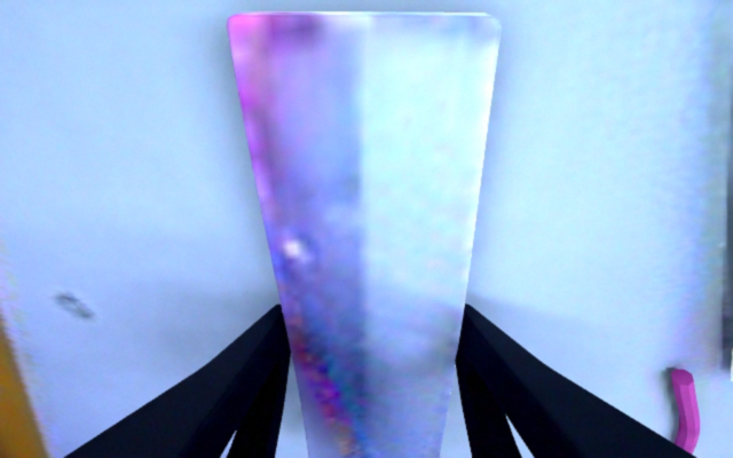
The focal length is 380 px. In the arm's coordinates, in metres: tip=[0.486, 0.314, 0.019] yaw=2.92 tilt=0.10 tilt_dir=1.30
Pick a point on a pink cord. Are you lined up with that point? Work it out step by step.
Pink cord: at (691, 409)
Spot straight below the gripper: (372, 290)
Gap right in the image ≈ 0.116 m
Gap up in the image ≈ -0.053 m
Image right, in the arm's axes = (cos(yaw), sin(yaw)) = (cos(2.92), sin(2.92)) = (-0.976, 0.220)
Image up, in the arm's axes = (-sin(yaw), cos(yaw)) = (-0.220, -0.976)
Move = gap right * image right + gap up * image up = 0.116 * (-0.976, 0.220) + (-0.053) * (-0.220, -0.976) = (-0.102, 0.077) m
Goal = tip + move = (0.486, 0.314) + (-0.102, 0.077) = (0.384, 0.391) m
Length of the move = sqrt((-0.102)^2 + 0.077^2) = 0.128 m
Lined up (within 0.02 m)? 0.128 >= 0.02, so no
